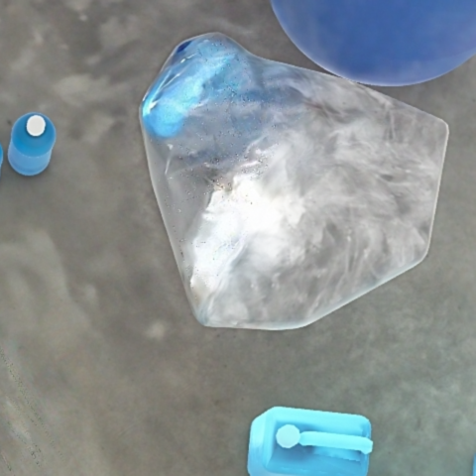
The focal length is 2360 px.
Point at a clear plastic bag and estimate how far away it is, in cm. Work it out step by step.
Location: (248, 210)
Opposite edges: (146, 155), (424, 257)
Size in the image = sqrt((424 - 146)**2 + (257 - 155)**2) = 296 px
True size ~ 53.0 cm
Distance from the camera = focal length * true size / size in the image = 2360 * 53.0 / 296 = 422.6 cm
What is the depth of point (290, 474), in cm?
401.5
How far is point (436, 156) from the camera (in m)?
4.147
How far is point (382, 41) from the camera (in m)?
3.981
